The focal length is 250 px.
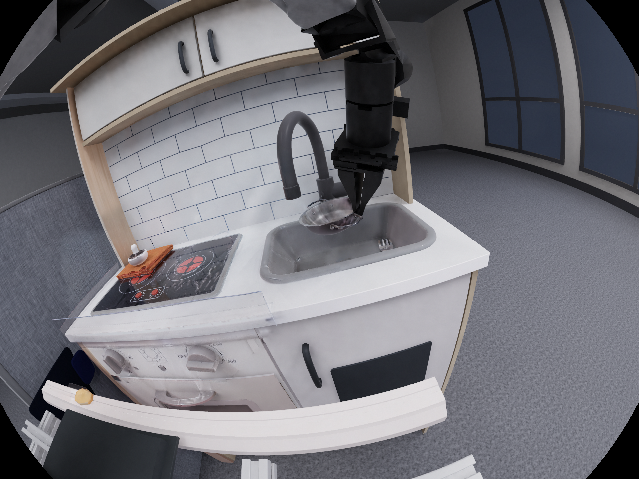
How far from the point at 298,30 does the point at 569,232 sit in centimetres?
203.3

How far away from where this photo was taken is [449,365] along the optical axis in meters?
0.356

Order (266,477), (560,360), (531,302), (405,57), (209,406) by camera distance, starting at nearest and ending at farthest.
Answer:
(266,477)
(405,57)
(209,406)
(560,360)
(531,302)

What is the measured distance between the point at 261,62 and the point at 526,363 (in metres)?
1.147

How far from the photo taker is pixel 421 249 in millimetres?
284

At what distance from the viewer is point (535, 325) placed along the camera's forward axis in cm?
70.8

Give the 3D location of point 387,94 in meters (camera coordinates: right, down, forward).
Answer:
(0.073, -0.156, 0.227)

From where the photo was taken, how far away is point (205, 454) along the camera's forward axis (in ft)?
1.785

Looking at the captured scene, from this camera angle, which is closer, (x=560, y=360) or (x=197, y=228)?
(x=197, y=228)

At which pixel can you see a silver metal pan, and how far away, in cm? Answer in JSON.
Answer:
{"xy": [330, 217], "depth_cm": 39.8}

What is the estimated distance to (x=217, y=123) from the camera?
0.397 m

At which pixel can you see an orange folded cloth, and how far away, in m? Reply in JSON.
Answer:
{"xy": [144, 269], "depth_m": 0.377}

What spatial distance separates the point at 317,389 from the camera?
0.328 m

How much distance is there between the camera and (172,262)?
1.299 feet

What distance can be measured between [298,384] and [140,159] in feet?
1.690

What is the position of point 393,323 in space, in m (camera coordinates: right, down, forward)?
(0.090, 0.102, 0.279)

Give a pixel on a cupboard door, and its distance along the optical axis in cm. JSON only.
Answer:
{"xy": [125, 81], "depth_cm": 27.8}

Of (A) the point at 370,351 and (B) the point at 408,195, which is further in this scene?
(B) the point at 408,195

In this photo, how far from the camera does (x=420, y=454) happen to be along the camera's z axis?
0.473m

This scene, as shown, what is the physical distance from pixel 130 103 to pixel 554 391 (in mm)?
1366

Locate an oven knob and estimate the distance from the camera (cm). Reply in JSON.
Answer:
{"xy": [197, 363], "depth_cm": 25.7}
